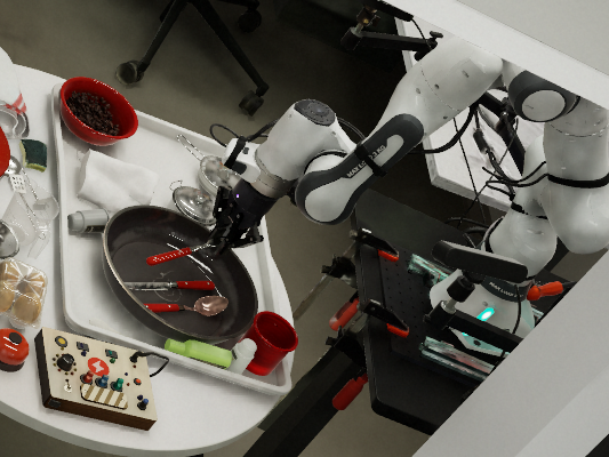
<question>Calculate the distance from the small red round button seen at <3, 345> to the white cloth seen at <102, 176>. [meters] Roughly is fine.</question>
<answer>roughly 0.5 meters</answer>
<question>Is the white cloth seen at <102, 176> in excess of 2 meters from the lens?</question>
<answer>yes</answer>
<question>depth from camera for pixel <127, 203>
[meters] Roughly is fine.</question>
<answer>roughly 3.3 meters</answer>
